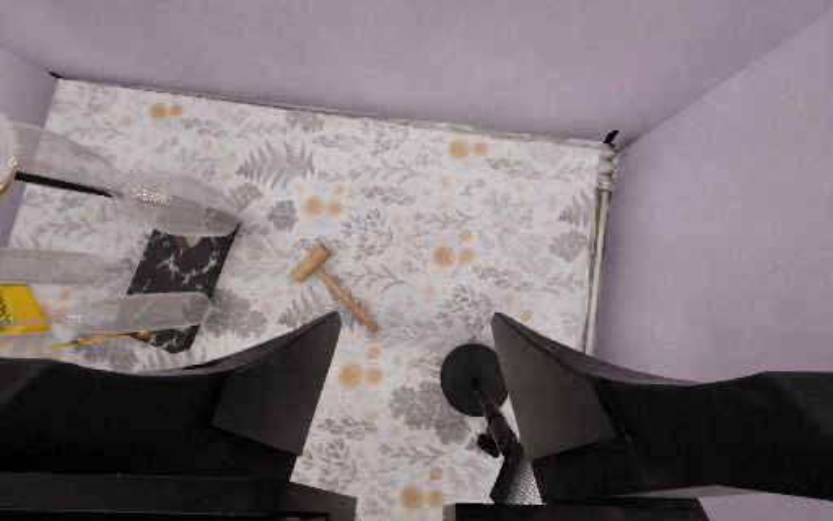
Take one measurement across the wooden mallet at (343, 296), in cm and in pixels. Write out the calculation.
Physical span: about 17.5 cm
Edges: (305, 258), (377, 330)
Apparent span = sqrt((377 - 305)^2 + (330 - 258)^2) = 102 px
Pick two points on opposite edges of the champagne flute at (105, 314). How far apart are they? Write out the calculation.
Physical span: about 4.0 cm
Edges: (104, 297), (107, 333)
Apparent span = sqrt((107 - 104)^2 + (333 - 297)^2) = 36 px
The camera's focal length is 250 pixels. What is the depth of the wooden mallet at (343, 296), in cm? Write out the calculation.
Depth = focal length * physical span / apparent span = 250 * 17.5 / 102 = 42.9 cm
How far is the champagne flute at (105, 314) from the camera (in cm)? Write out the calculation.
Depth = focal length * physical span / apparent span = 250 * 4.0 / 36 = 27.8 cm
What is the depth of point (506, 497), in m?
0.184
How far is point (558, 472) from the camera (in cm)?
8.5
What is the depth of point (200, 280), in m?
0.447
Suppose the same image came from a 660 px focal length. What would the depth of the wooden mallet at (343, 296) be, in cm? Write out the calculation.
Depth = focal length * physical span / apparent span = 660 * 17.5 / 102 = 113.2 cm
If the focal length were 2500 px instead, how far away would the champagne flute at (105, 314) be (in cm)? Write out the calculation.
Depth = focal length * physical span / apparent span = 2500 * 4.0 / 36 = 277.8 cm
